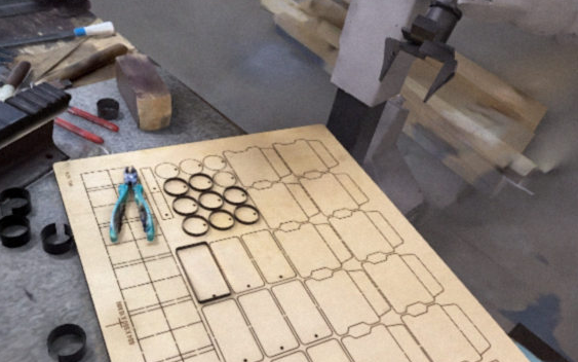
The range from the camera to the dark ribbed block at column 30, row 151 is 87.5 cm.
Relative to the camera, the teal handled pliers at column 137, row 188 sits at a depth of 85.2 cm.
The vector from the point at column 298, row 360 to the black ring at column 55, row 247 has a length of 38.2 cm.
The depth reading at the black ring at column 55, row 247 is 75.1 cm.
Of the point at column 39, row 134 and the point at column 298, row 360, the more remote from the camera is the point at column 39, row 134.
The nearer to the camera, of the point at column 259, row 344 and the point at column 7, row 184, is the point at column 259, row 344.
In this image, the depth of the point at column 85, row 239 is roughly 77.1 cm.
